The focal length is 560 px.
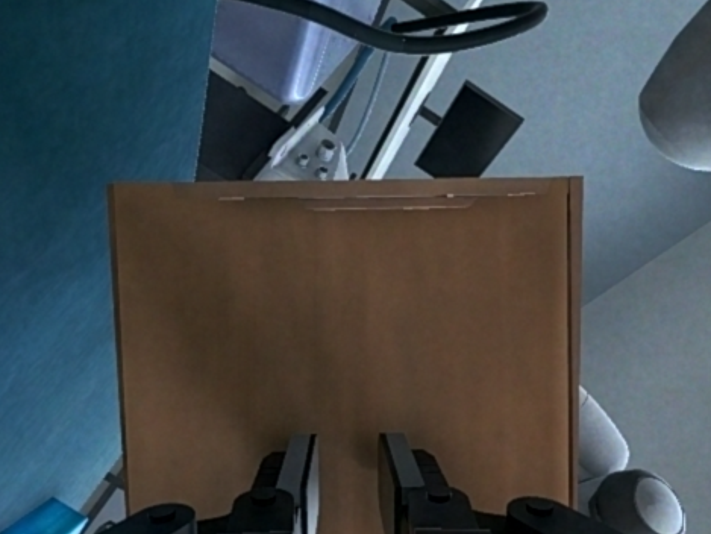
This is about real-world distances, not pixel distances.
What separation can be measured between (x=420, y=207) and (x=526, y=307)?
40 mm

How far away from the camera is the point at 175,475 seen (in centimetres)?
15.2

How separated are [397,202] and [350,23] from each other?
32.3 centimetres

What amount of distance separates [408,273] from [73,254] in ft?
1.058

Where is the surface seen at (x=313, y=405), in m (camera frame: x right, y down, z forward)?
(-0.012, 0.040, 0.156)

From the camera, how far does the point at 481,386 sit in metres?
0.155

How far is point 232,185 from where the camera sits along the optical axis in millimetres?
157

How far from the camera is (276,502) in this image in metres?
0.105

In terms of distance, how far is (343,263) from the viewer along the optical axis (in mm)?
160

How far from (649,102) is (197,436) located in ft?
1.468

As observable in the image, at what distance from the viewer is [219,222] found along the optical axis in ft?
0.518

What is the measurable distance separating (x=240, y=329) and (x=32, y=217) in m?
0.238

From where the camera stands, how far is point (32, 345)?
0.415 m

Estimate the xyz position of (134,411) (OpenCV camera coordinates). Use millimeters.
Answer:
(-61, 41, 152)

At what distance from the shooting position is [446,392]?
0.156m

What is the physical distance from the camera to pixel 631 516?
0.598 m

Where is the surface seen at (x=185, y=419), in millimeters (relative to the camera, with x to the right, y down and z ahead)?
(-48, 43, 153)
